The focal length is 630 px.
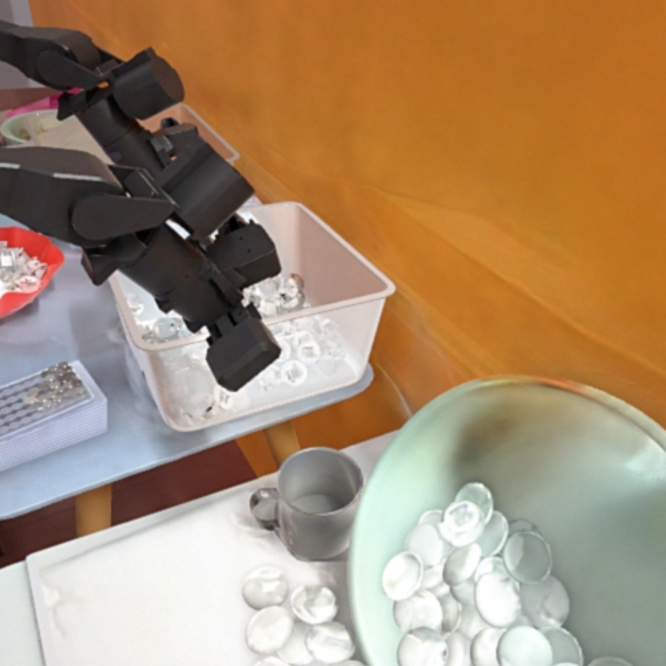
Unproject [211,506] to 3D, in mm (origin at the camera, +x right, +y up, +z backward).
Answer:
(-133, -192, -712)

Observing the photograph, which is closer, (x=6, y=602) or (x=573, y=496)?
(x=573, y=496)

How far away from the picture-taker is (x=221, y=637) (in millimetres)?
594

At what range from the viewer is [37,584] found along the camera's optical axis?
63.0 centimetres

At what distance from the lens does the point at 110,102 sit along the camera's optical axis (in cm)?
76.4

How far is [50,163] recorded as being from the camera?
0.461 meters

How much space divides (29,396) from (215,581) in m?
0.287

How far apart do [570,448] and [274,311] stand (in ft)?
1.525

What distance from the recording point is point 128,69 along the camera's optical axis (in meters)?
0.742

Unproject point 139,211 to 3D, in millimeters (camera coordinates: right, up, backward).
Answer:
(-146, 92, -485)

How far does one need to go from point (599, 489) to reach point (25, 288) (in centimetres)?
75.1

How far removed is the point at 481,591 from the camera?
54.5cm

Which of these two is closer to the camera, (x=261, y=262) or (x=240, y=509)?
(x=261, y=262)

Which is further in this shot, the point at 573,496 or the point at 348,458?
the point at 348,458

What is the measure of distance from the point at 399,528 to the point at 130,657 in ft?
0.879

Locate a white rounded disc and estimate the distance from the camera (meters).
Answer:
(328, 635), 0.579 meters

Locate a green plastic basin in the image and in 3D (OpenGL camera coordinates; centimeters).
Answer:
(632,599), at (24.5, -21.8, -51.1)

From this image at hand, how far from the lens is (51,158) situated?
1.548ft

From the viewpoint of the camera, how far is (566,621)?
54.2 cm
